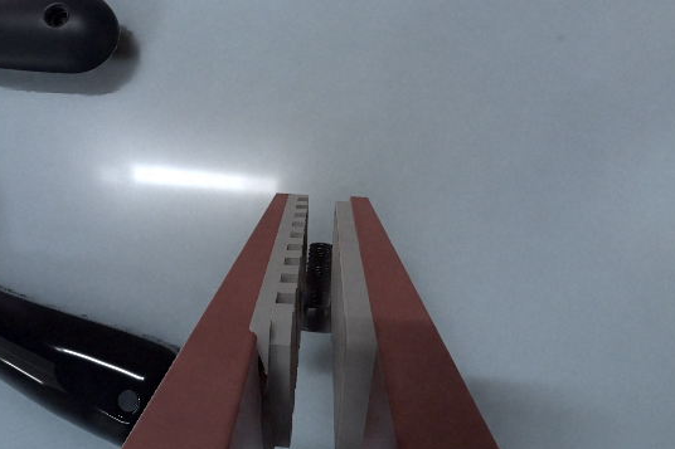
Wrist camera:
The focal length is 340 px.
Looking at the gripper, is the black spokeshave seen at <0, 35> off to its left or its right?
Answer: left
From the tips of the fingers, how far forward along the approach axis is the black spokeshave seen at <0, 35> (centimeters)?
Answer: 4.1
